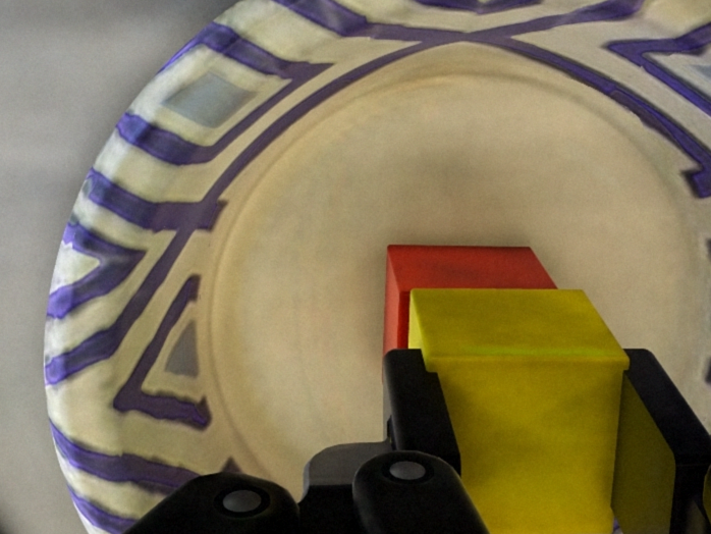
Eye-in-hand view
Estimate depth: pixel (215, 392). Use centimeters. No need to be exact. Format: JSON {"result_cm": 22}
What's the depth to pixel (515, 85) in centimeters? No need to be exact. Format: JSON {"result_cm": 21}
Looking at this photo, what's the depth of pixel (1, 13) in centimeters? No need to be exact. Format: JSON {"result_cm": 21}
